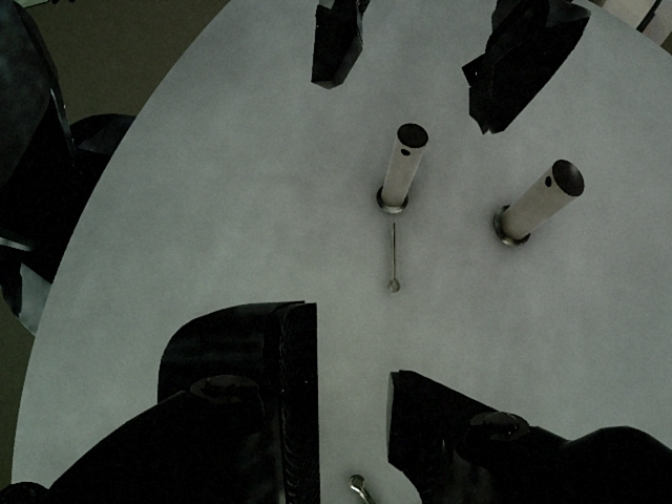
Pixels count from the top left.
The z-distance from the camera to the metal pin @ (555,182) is 13 centimeters.
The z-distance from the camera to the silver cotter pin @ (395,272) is 18 centimeters.
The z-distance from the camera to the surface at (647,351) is 17 centimeters.
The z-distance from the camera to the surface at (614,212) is 20 centimeters.
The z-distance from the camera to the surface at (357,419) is 16 centimeters.
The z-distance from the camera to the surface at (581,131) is 22 centimeters.
